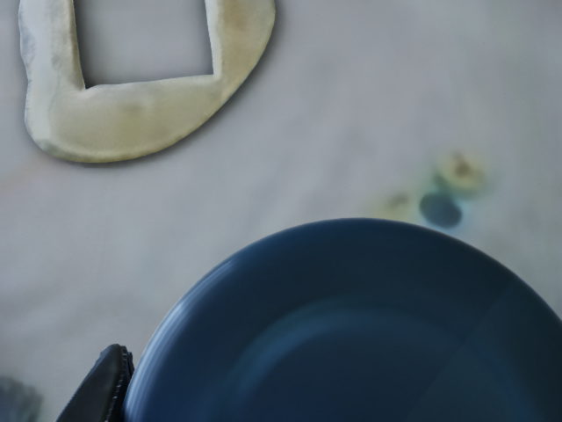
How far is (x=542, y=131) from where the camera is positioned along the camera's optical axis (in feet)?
1.345

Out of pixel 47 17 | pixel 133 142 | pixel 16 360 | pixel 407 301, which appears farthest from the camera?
pixel 47 17

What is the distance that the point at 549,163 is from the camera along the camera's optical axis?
0.404 metres

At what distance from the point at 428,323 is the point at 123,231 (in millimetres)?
322

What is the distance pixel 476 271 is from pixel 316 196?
304 mm

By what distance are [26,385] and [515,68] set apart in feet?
1.149

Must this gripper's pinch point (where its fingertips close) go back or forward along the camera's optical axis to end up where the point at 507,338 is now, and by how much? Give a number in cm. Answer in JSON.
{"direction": "back", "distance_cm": 1.8}

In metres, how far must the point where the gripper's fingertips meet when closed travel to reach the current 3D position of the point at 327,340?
0.019

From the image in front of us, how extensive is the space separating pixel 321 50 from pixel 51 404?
266mm

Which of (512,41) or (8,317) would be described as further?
(512,41)

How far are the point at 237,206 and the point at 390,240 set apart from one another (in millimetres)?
303

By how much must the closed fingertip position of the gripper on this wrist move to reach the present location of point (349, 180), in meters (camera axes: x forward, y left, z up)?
(0.292, -0.029, 0.043)

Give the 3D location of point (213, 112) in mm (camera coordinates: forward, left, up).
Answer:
(410, 41, 60)

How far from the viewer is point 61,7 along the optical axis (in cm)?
42.8

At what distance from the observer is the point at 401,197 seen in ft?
1.309

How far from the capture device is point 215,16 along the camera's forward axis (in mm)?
418

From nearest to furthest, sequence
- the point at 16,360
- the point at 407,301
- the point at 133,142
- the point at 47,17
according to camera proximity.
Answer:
the point at 407,301 < the point at 16,360 < the point at 133,142 < the point at 47,17

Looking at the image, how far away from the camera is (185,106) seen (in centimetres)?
40.7

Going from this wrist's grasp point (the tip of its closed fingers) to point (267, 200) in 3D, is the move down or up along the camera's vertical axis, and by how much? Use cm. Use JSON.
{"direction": "up", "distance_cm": 3.1}

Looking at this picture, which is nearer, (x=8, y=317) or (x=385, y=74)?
(x=8, y=317)

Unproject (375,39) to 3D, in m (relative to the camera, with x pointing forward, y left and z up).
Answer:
(0.428, -0.061, 0.111)

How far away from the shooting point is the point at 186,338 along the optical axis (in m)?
0.093

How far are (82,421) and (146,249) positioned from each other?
30.7 centimetres

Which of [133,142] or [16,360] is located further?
[133,142]

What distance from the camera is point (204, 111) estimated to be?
1.341ft

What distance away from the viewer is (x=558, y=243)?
391mm

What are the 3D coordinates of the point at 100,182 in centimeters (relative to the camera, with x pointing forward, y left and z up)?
(40.3, 10.9, 1.7)
